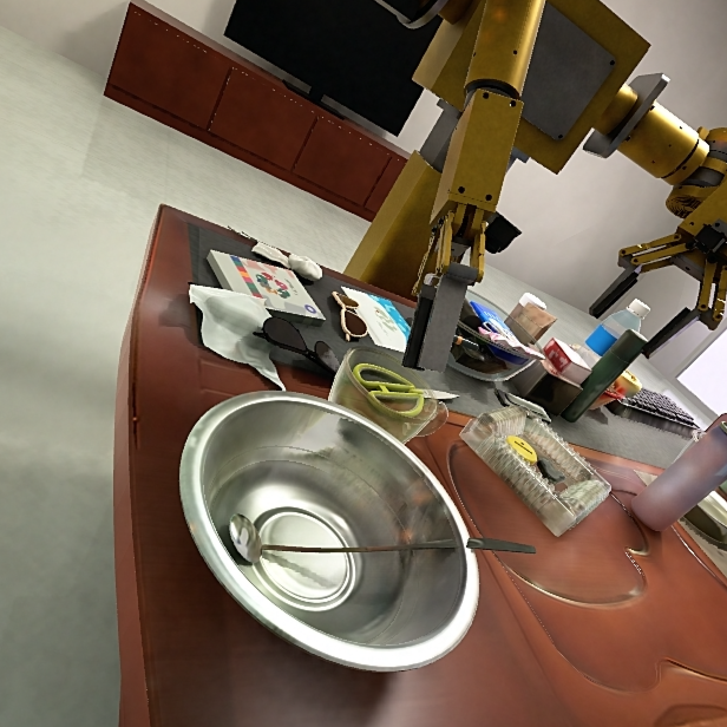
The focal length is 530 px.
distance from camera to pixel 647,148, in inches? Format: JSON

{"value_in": 41.0}

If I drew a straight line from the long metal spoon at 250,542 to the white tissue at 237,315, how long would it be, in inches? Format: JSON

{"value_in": 11.1}

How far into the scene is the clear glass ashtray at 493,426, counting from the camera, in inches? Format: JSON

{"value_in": 27.1}

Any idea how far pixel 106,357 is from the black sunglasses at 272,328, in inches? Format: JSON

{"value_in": 34.5}

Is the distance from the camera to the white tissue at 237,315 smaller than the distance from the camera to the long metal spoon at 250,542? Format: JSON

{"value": false}

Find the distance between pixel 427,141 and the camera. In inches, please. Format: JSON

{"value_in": 43.2}

